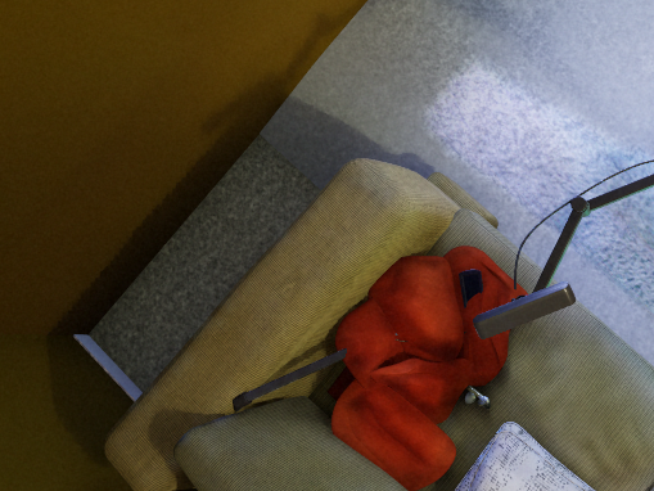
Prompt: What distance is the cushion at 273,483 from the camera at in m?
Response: about 2.46 metres

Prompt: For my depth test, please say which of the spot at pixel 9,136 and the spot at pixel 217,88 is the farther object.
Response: the spot at pixel 217,88

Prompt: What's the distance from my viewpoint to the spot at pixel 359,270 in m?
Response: about 2.57 metres

